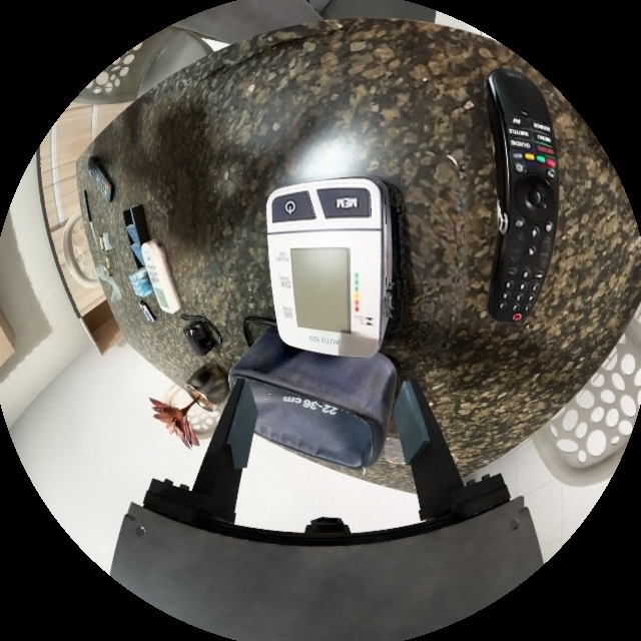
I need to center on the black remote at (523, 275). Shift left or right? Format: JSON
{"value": "right"}

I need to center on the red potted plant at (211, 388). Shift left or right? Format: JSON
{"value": "left"}

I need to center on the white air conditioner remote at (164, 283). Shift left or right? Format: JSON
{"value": "left"}

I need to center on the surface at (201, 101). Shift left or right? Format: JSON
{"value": "left"}

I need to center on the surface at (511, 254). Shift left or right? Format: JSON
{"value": "right"}

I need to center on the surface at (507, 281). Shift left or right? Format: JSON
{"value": "right"}

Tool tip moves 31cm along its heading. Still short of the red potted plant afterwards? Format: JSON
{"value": false}

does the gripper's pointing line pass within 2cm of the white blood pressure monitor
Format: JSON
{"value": false}

